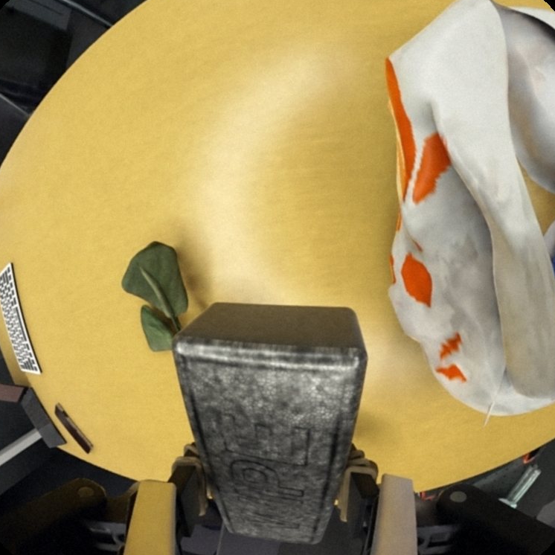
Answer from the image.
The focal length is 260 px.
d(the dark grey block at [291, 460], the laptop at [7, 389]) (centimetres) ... 102
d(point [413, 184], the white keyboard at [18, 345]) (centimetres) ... 92
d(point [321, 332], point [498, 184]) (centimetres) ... 12
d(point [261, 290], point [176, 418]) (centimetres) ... 26
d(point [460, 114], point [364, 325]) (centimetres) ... 21
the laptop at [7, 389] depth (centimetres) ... 48
